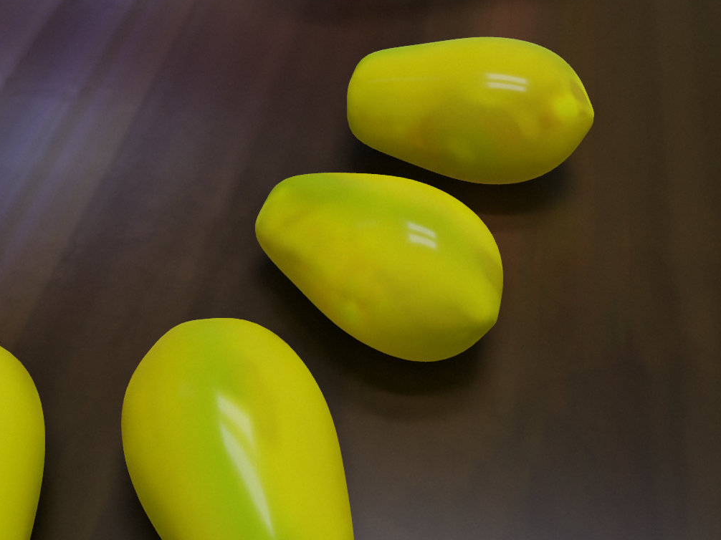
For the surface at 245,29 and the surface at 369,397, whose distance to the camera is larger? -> the surface at 245,29
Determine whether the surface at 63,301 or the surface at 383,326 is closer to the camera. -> the surface at 383,326
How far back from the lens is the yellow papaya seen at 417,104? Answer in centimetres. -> 43.2 centimeters
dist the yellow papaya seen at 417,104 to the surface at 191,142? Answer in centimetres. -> 12.2 centimeters
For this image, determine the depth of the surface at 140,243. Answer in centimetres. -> 44.1 centimeters
